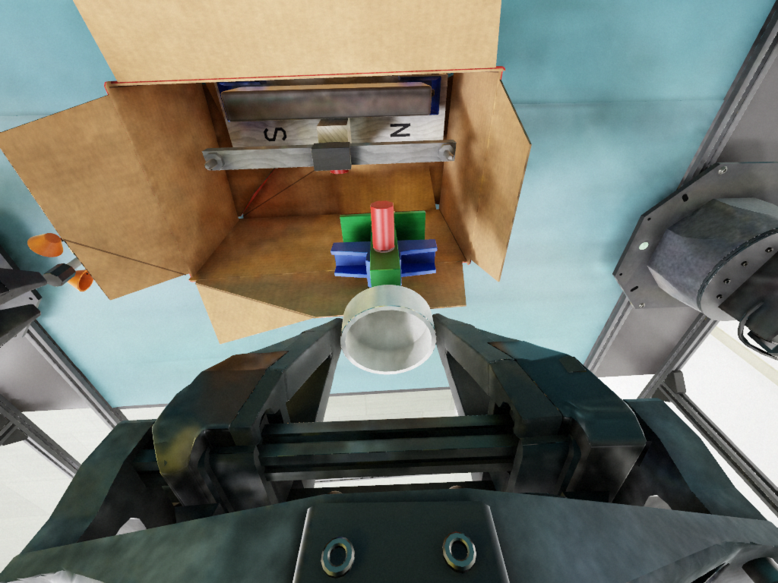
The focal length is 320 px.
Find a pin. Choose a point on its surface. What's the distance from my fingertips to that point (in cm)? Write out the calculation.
Where the fingertips would meet: pixel (387, 329), depth ~ 16.4 cm
Pin: pixel (383, 218), depth ~ 17.9 cm
Forward = object depth - fingertip depth = 17.9 - 16.4 = 1.5 cm
Right of the fingertips ~ -0.3 cm
Down from the fingertips ~ -6.1 cm
Distance = sqrt(forward**2 + right**2 + down**2) = sqrt(1.5**2 + (-0.3)**2 + (-6.1)**2) = 6.3 cm
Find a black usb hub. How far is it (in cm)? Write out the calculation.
Position in the image: (235, 104)
Edge pixels: (224, 104), (431, 98)
Span in pixels = sqrt((431 - 224)**2 + (104 - 98)**2) = 207 px
Real span ~ 16.1 cm
Distance from the camera = focal length * real span / span in pixels = 320 * 16.1 / 207 = 24.9 cm
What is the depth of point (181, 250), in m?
0.26
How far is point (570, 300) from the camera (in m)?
0.49
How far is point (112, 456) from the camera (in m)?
0.08
